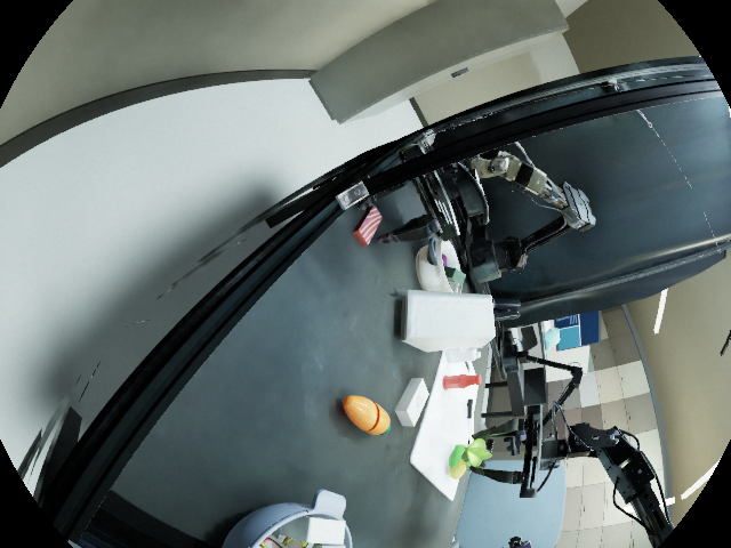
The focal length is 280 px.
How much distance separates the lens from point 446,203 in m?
0.37

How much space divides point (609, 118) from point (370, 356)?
0.95 m

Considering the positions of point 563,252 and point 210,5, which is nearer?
point 210,5

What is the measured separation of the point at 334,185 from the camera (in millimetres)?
952

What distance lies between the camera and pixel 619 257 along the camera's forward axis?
73.1 cm

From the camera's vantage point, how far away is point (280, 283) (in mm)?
254

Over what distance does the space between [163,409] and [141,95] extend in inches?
47.33

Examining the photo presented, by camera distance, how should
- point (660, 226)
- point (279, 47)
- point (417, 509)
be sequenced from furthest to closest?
point (279, 47) → point (660, 226) → point (417, 509)

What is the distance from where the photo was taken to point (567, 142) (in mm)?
623

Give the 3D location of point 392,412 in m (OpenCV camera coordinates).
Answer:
(0.038, 0.195, 0.353)

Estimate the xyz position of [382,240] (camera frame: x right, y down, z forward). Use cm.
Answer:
(2.4, -5.0, 40.3)

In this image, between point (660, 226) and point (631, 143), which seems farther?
point (660, 226)

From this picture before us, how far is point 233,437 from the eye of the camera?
174mm

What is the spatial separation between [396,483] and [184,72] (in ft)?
4.75

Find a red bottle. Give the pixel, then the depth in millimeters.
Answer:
[452,381], 485 millimeters

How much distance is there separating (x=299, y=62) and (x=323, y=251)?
5.553ft

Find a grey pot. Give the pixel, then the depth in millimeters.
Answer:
[246,537], 112 millimeters

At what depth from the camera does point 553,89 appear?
542 mm

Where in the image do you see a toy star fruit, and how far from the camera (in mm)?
(474, 458), 339 mm

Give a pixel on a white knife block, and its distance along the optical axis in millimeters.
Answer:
[467,313], 389 millimeters

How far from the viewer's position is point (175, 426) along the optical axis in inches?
5.53
